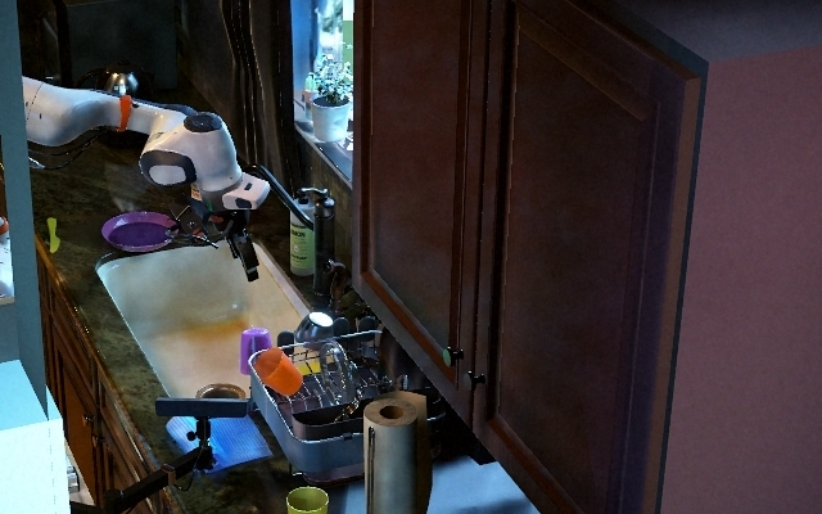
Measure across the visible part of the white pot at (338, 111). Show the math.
Physical span ~ 19.3 cm
Edge pixels: (330, 61), (333, 142)
Span in the image = sqrt((333 - 330)**2 + (142 - 61)**2) = 81 px
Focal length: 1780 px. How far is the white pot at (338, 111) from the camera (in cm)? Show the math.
Distance = focal length * physical span / span in the image = 1780 * 19.3 / 81 = 424.1 cm
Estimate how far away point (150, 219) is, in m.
4.365
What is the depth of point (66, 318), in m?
4.178
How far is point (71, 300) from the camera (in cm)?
403.4
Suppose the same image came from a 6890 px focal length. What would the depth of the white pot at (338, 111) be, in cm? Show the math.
Distance = focal length * physical span / span in the image = 6890 * 19.3 / 81 = 1641.7 cm
